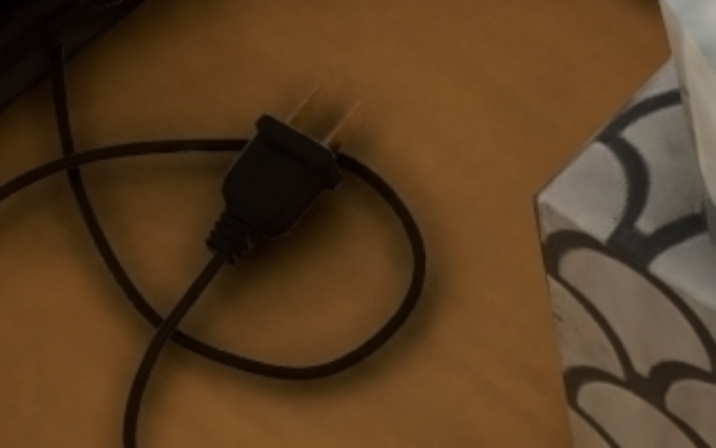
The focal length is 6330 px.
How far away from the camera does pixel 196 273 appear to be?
62.59 inches

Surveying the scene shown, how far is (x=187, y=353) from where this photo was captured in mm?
1574

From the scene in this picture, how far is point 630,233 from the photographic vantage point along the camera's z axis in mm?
1413

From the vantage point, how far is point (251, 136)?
1615mm

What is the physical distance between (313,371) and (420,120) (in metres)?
0.085

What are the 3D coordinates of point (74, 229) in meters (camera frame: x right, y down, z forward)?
(-0.072, 0.001, 1.604)

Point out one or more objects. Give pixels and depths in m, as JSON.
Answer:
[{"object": "black cable", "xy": [264, 200], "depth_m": 1.579}]

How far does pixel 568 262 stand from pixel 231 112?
0.209m

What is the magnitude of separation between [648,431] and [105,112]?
22.4 centimetres

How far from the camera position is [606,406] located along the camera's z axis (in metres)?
1.469

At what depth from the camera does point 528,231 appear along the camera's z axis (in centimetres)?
158.4

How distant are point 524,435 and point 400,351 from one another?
42mm

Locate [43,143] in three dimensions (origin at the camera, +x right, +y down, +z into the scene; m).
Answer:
(-0.081, -0.021, 1.623)

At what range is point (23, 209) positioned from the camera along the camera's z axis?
1610 mm

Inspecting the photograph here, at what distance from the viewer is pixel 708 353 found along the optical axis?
141.5 centimetres
